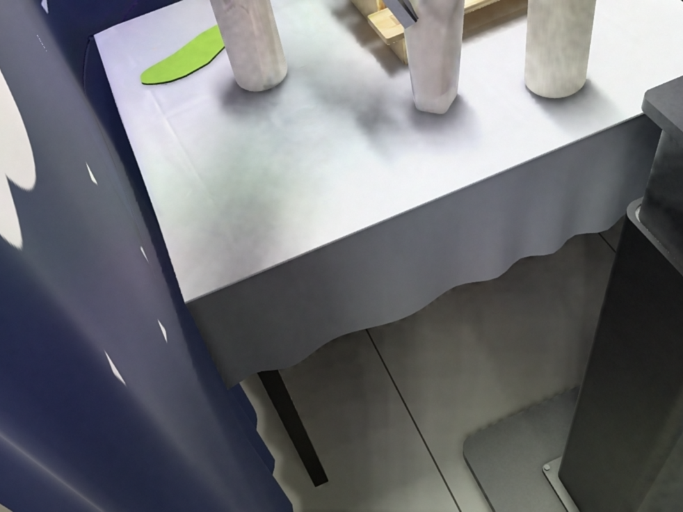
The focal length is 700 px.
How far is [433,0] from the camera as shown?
0.782 metres

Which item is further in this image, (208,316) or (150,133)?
(150,133)

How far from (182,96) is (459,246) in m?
0.459

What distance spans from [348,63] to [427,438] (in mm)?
788

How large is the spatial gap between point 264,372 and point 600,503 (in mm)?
581

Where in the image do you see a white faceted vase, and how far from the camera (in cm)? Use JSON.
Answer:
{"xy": [436, 22], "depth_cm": 79.8}

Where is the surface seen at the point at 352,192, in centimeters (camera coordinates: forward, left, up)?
(86.4, -1.3, 7.7)

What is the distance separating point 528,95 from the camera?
922 mm

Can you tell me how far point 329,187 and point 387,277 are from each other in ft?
0.453

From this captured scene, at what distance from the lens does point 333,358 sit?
157.6 centimetres

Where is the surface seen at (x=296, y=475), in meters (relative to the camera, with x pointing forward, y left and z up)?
(1.425, 0.091, -0.445)

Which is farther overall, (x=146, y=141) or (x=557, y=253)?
(x=557, y=253)

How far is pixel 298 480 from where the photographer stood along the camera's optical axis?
4.653ft

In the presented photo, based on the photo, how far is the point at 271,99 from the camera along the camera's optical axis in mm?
994

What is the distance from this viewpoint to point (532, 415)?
1381 mm

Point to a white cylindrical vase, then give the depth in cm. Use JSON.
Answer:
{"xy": [237, 24], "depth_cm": 91.7}

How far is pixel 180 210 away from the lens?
889 millimetres

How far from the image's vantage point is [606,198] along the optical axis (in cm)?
96.7

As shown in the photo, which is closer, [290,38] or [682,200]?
[682,200]
